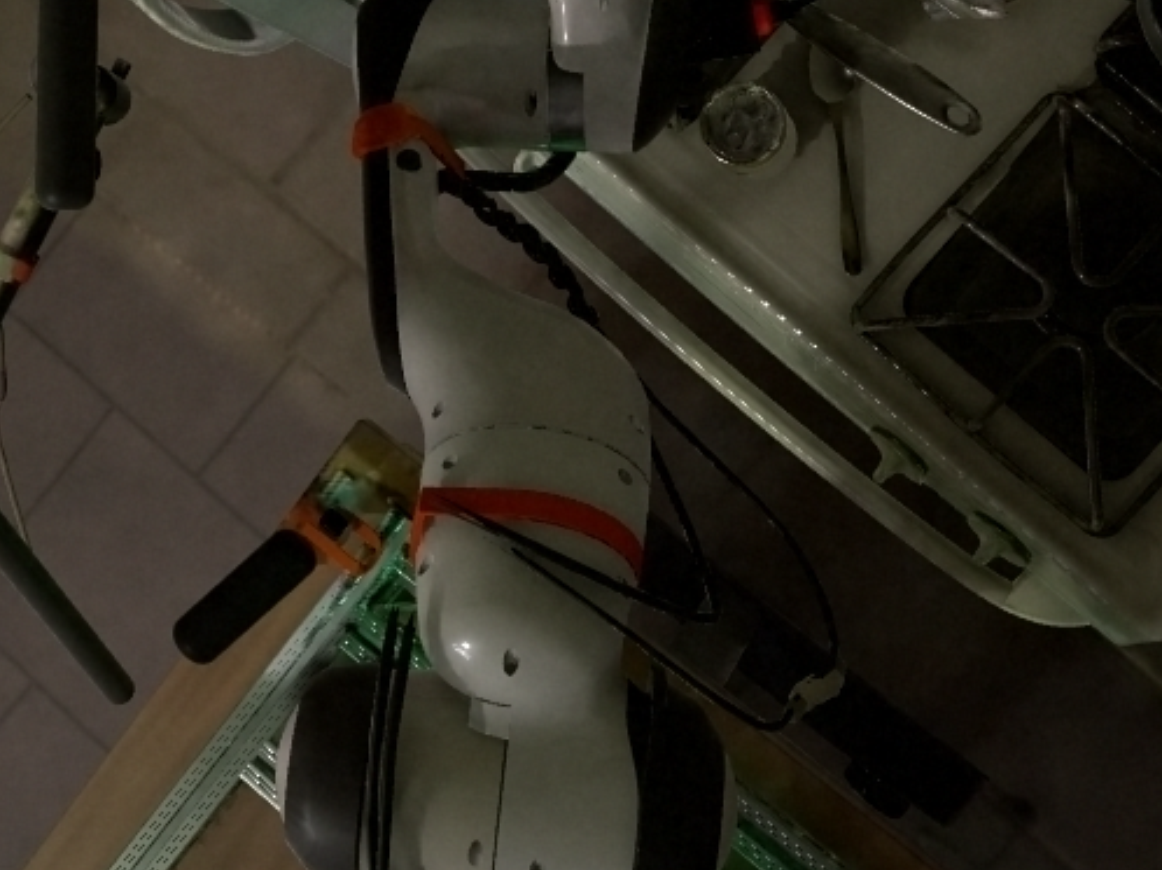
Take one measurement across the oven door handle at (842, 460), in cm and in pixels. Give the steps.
Real span: about 50.0 cm
Edges: (518, 212), (1060, 627)
Span in the image = sqrt((1060 - 518)^2 + (627 - 212)^2) = 683 px
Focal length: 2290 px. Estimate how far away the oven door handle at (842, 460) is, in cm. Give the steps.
Distance from the camera = focal length * real span / span in the image = 2290 * 50.0 / 683 = 167.6 cm
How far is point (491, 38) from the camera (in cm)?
122.2
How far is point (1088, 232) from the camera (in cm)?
153.8
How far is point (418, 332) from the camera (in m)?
1.129
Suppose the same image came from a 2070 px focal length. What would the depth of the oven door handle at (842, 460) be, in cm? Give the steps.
Distance from the camera = focal length * real span / span in the image = 2070 * 50.0 / 683 = 151.5 cm
